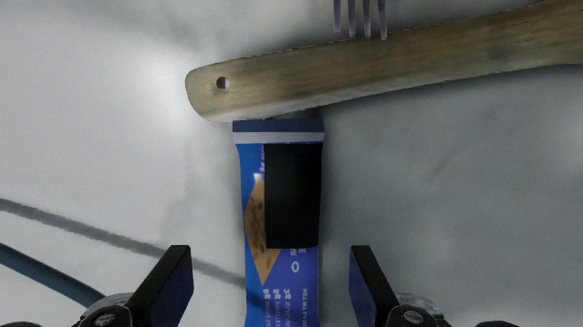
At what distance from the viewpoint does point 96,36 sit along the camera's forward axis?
0.562 feet

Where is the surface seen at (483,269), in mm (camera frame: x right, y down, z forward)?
(122, 67, 202)

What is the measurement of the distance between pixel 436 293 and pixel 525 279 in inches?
2.21

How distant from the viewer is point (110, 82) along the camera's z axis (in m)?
0.177

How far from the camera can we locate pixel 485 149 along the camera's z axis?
0.184 m

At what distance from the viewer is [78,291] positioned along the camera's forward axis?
151 millimetres

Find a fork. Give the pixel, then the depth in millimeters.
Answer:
(383,27), 117 millimeters

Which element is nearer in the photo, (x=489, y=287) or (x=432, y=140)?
(x=432, y=140)

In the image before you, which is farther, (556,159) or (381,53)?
(556,159)

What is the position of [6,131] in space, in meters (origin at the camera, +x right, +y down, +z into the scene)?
(-0.165, -0.019, 0.184)

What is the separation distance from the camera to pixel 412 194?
7.51 inches

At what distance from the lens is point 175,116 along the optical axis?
7.13 inches

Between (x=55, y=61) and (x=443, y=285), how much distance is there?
26.7 cm

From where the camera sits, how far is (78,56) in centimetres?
17.4

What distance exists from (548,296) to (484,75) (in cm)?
15.2

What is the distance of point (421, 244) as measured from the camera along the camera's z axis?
0.651ft

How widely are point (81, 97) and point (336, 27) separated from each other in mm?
149

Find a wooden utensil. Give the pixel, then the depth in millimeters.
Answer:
(431, 51), 164 millimeters

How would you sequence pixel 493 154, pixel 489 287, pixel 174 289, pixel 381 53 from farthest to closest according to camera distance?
pixel 489 287
pixel 493 154
pixel 381 53
pixel 174 289
